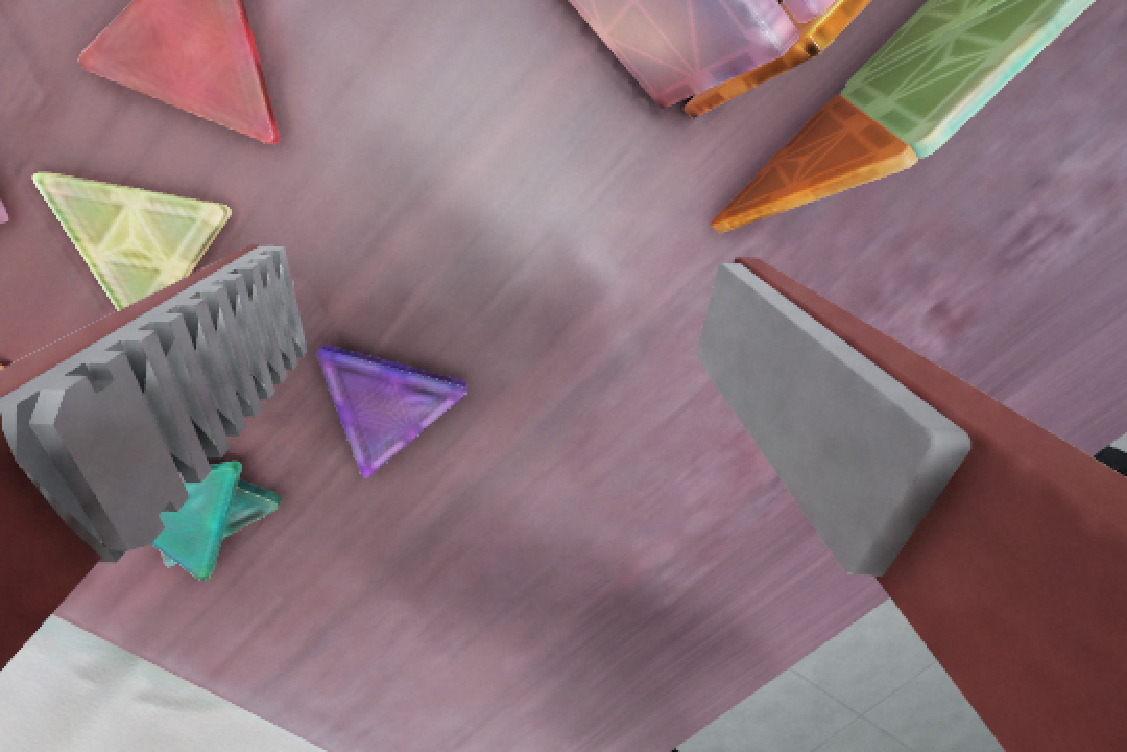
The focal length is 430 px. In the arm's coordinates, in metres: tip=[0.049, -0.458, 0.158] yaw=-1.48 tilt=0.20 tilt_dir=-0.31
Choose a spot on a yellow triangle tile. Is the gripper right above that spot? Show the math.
Yellow triangle tile: at (180, 230)
Where the gripper would land: (486, 233)
Error right in the picture ~ -0.125 m
Error up in the picture ~ 0.000 m
Picture right, in the arm's axes = (cos(yaw), sin(yaw)) = (cos(-1.48), sin(-1.48)) = (0.091, -0.996)
Picture up, in the arm's axes = (-sin(yaw), cos(yaw)) = (0.996, 0.091)
Move = error right * picture right + error up * picture up = -0.125 * (0.091, -0.996) + 0.000 * (0.996, 0.091) = (-0.011, 0.124) m
Target = tip + move = (0.049, -0.458) + (-0.011, 0.124) = (0.038, -0.334) m
Distance to move = sqrt((-0.011)**2 + 0.124**2) = 0.124 m
Lined up (within 0.02 m)? 0.124 >= 0.02, so no
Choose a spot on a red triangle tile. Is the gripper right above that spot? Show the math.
Red triangle tile: at (159, 32)
Where the gripper would land: (486, 233)
Error right in the picture ~ -0.119 m
Error up in the picture ~ 0.071 m
Picture right, in the arm's axes = (cos(yaw), sin(yaw)) = (cos(-1.48), sin(-1.48)) = (0.091, -0.996)
Picture up, in the arm's axes = (-sin(yaw), cos(yaw)) = (0.996, 0.091)
Move = error right * picture right + error up * picture up = -0.119 * (0.091, -0.996) + 0.071 * (0.996, 0.091) = (0.060, 0.125) m
Target = tip + move = (0.049, -0.458) + (0.060, 0.125) = (0.109, -0.333) m
Distance to move = sqrt(0.060**2 + 0.125**2) = 0.139 m
Lined up (within 0.02 m)? 0.139 >= 0.02, so no
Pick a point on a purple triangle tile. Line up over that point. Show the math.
Purple triangle tile: at (362, 389)
Where the gripper would land: (486, 233)
Error right in the picture ~ -0.058 m
Error up in the picture ~ -0.072 m
Picture right, in the arm's axes = (cos(yaw), sin(yaw)) = (cos(-1.48), sin(-1.48)) = (0.091, -0.996)
Picture up, in the arm's axes = (-sin(yaw), cos(yaw)) = (0.996, 0.091)
Move = error right * picture right + error up * picture up = -0.058 * (0.091, -0.996) + (-0.072) * (0.996, 0.091) = (-0.077, 0.051) m
Target = tip + move = (0.049, -0.458) + (-0.077, 0.051) = (-0.028, -0.407) m
Distance to move = sqrt((-0.077)**2 + 0.051**2) = 0.092 m
Already lined up (within 0.02 m)? 0.092 >= 0.02, so no
